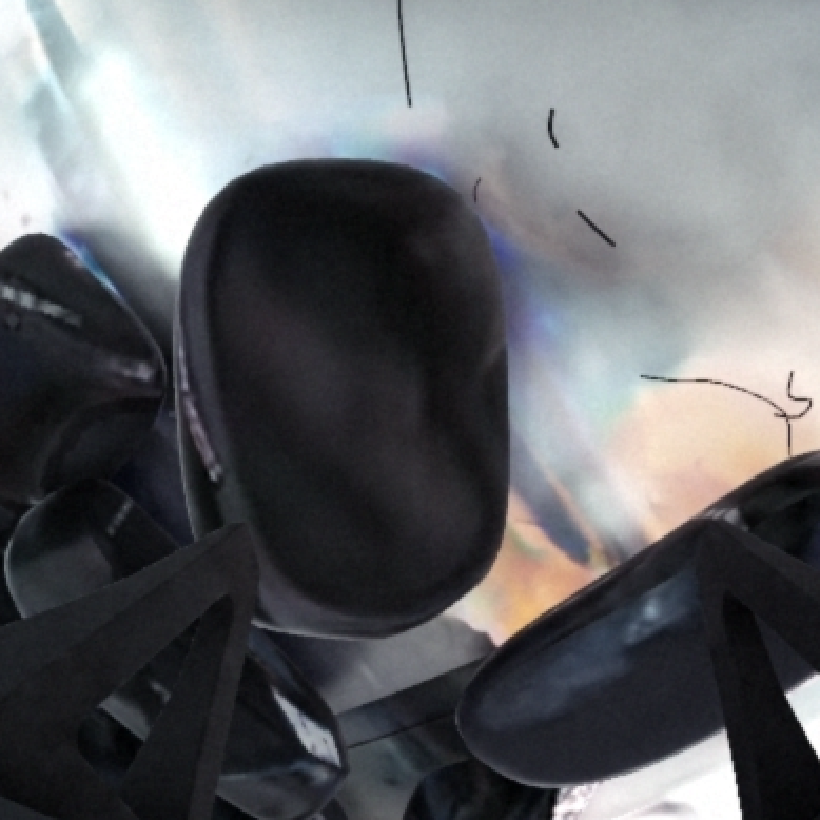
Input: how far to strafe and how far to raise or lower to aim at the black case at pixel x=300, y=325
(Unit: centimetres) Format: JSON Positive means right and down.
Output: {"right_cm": -3.6, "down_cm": -3.6}
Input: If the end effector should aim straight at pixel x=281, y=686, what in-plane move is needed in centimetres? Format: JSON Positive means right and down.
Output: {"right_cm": -6.1, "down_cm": 8.4}
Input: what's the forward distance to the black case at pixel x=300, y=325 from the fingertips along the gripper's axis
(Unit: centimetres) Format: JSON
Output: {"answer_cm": 2.5}
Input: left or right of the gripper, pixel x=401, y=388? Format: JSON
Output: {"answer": "left"}
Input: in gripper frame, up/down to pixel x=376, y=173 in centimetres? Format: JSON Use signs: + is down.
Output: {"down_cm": -6.5}
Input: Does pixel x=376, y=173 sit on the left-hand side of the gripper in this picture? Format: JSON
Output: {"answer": true}
